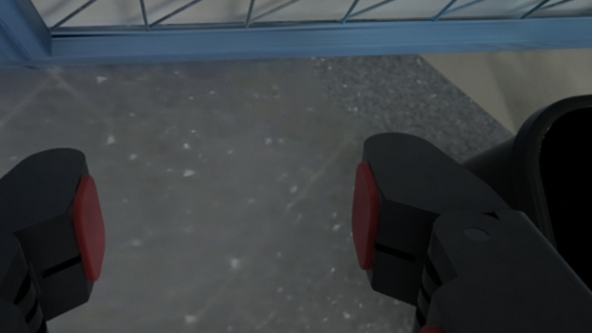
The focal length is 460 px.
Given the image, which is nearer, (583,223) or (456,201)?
(456,201)

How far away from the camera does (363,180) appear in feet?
0.541

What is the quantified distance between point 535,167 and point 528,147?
0.013m

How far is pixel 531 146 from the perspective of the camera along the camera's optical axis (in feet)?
1.064

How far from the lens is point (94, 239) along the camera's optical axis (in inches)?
6.20

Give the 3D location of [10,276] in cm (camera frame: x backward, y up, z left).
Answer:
(-11.2, -2.9, 7.4)

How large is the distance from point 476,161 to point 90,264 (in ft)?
1.107

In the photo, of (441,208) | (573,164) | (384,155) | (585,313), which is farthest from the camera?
(573,164)

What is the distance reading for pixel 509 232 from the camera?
0.134 meters

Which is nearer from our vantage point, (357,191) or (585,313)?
(585,313)

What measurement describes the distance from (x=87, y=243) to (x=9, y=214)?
0.086ft

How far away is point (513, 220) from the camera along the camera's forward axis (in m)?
0.138

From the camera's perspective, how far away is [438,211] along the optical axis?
0.144 m

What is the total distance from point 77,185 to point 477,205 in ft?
0.415

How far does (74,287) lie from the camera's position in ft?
0.484

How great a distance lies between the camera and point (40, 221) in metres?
0.130

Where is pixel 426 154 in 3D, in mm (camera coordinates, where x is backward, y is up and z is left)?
(-174, 5, -45)

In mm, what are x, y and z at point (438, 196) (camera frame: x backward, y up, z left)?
(-151, -9, -42)

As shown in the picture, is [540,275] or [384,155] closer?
[540,275]

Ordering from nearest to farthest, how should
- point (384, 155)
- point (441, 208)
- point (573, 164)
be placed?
1. point (441, 208)
2. point (384, 155)
3. point (573, 164)

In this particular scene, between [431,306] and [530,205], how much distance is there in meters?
0.234

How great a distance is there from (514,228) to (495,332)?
0.040 metres

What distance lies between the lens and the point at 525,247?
129 millimetres
